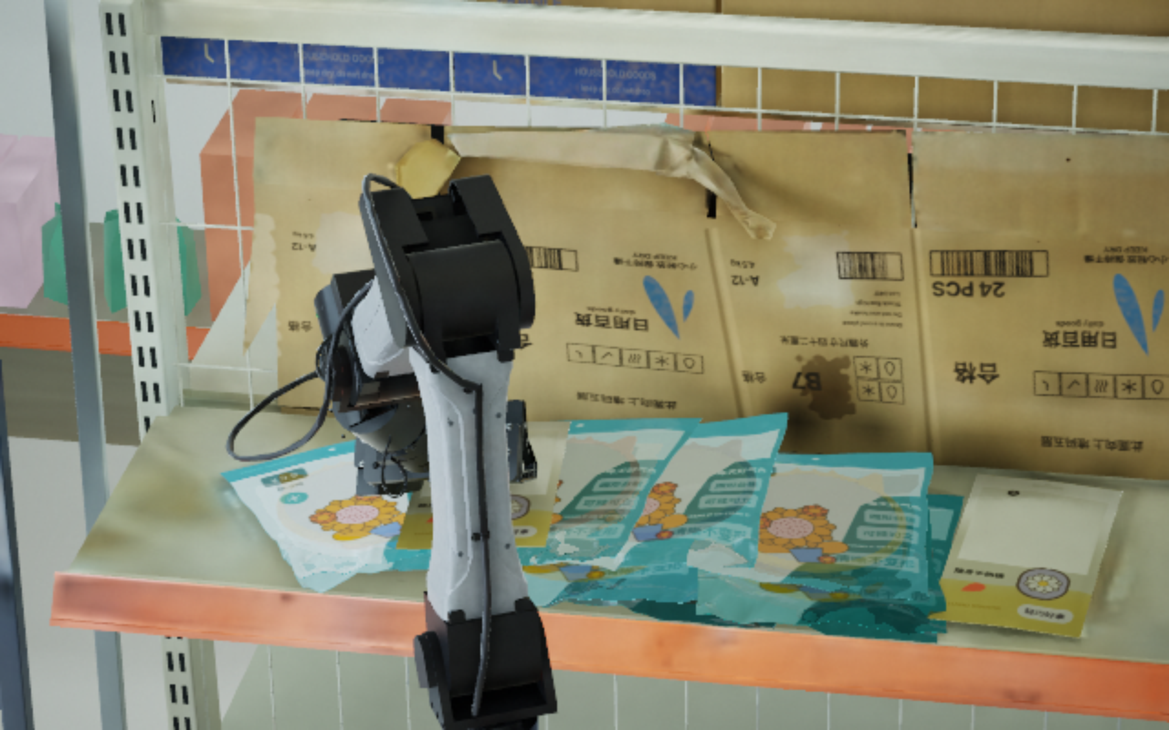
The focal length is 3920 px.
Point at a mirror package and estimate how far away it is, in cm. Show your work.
Position in the image: (1036, 541)
Edge pixels: (956, 534), (1097, 575)
Apparent size = sqrt((1097 - 956)**2 + (575 - 534)**2) = 147 px
Physical size ~ 12.0 cm
Distance = focal length * physical size / apparent size = 3920 * 12.0 / 147 = 320.0 cm
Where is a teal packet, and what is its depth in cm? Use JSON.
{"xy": [839, 628], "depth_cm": 294.9}
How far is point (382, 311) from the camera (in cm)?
278.0
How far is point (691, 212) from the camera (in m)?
3.078
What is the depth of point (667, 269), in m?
3.117
